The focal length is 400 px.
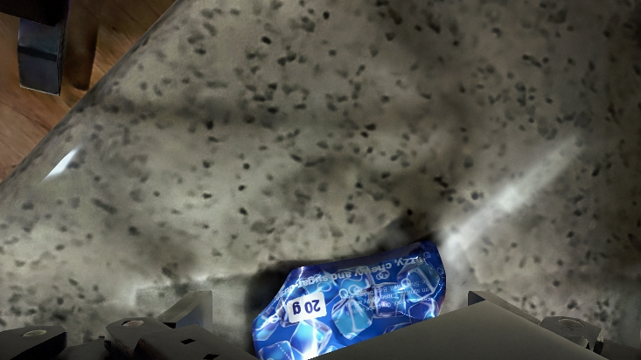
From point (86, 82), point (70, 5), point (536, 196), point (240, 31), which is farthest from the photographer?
point (86, 82)

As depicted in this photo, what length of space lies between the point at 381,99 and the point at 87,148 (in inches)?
4.03

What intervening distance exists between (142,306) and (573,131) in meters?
0.172

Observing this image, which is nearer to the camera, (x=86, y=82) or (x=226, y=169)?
(x=226, y=169)

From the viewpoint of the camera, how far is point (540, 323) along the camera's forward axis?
91mm

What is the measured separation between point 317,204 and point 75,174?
0.278ft

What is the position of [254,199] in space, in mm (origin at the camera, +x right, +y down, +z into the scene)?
(-24, 7, 145)

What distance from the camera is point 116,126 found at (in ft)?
0.446

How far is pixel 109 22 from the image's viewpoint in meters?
0.917

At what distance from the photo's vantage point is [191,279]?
0.492 ft

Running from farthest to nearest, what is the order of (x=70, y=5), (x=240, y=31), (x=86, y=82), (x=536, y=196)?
(x=86, y=82)
(x=70, y=5)
(x=536, y=196)
(x=240, y=31)

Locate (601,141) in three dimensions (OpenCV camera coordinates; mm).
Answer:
(104, -14, 151)

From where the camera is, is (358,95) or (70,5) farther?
(70,5)

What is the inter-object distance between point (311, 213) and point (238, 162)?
3.2 centimetres

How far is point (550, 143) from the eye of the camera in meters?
0.150

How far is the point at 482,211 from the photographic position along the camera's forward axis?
0.504 ft

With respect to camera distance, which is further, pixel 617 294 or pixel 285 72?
pixel 617 294

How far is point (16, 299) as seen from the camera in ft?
0.479

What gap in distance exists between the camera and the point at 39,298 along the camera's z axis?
0.481ft

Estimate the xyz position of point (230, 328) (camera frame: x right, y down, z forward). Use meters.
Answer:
(-0.035, 0.058, 0.156)

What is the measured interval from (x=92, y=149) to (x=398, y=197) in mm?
109

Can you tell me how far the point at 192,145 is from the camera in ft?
0.457

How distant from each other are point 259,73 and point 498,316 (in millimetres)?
126
